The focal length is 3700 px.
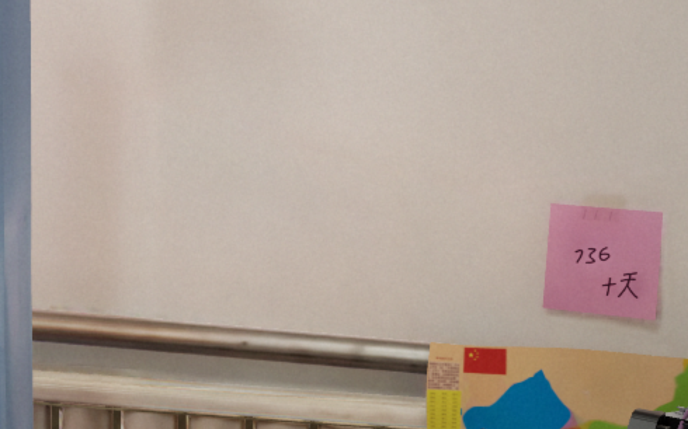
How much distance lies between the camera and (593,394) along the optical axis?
4485 mm

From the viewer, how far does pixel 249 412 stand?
14.946 feet

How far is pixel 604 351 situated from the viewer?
447.8 centimetres

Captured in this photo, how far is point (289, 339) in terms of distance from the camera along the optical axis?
451.8 cm

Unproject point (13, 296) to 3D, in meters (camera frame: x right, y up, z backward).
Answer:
(-0.363, -0.090, -4.068)

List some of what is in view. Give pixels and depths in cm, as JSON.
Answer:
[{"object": "radiator", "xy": [337, 405], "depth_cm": 454.3}, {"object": "metal pipe", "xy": [236, 341], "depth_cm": 452.2}]

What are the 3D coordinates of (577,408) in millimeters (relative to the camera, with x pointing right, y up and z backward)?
(283, -236, -4488)

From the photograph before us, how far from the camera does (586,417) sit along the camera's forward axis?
4.49 metres

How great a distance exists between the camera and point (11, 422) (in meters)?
4.12

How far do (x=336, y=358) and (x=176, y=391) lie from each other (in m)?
0.21

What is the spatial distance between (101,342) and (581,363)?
0.59 metres

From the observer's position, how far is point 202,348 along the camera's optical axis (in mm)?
4528

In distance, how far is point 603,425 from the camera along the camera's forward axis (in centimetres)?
448.6
